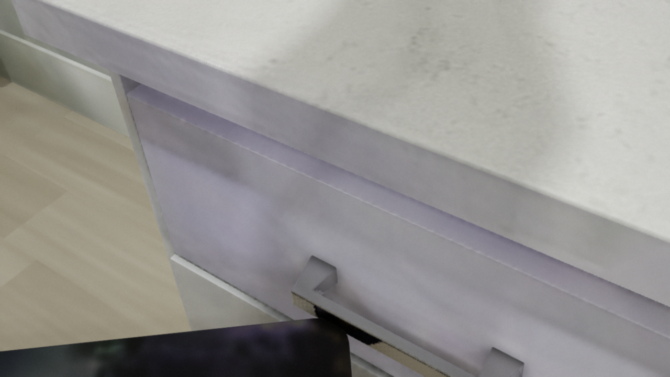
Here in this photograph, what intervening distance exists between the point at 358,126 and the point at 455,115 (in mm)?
46

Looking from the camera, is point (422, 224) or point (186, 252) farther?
point (186, 252)

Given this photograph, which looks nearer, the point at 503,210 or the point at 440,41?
the point at 503,210

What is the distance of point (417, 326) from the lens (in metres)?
0.48

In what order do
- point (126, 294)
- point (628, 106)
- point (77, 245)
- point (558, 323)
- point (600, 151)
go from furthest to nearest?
point (77, 245), point (126, 294), point (558, 323), point (628, 106), point (600, 151)

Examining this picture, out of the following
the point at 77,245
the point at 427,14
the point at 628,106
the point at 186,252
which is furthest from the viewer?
the point at 77,245

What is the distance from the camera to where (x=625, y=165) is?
330 millimetres

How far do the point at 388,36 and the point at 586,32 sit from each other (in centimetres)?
10.5

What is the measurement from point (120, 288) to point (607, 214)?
1.38 meters

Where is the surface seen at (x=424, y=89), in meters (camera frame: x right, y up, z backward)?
(0.044, 0.049, -0.381)

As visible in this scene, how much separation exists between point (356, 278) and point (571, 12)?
0.20 metres

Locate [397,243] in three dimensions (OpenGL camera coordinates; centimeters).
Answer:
(3.6, -3.1, -44.0)

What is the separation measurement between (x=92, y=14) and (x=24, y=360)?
0.708 feet

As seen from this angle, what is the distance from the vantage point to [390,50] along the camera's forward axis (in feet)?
1.34

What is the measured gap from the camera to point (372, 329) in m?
0.46

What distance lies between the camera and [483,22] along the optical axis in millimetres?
424

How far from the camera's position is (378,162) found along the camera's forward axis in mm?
377

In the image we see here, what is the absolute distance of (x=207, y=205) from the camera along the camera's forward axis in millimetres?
553

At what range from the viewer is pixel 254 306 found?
1.952 ft

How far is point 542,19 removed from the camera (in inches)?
16.61

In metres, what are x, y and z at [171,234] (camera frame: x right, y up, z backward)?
(-0.132, -0.037, -0.620)

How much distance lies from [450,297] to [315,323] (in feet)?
0.29

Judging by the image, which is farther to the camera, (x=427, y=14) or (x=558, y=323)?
(x=427, y=14)
